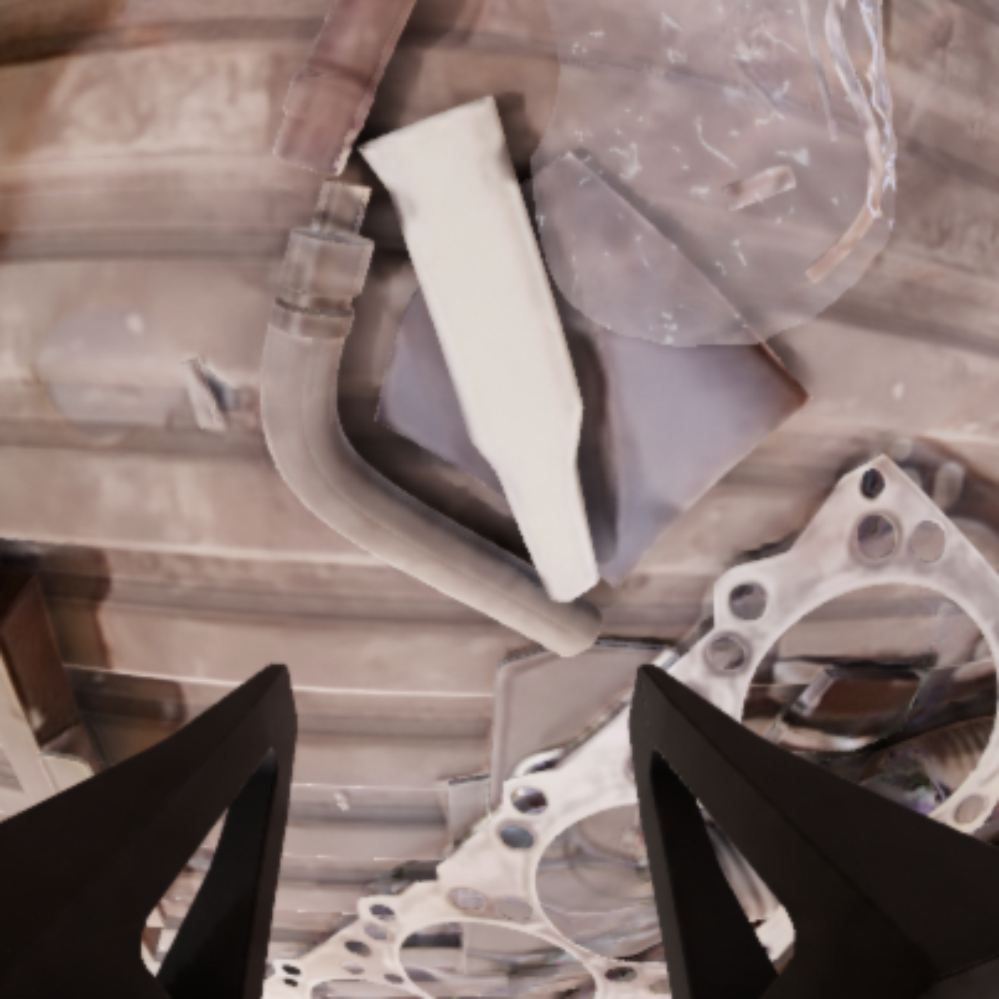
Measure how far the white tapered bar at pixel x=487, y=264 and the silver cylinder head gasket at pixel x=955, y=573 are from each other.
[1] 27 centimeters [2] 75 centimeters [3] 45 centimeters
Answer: [1] 27 centimeters
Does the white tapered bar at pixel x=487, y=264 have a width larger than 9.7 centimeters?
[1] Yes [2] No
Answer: [2] No
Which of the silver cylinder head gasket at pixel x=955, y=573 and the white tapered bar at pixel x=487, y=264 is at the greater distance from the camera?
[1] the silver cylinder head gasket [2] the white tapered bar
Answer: [1] the silver cylinder head gasket
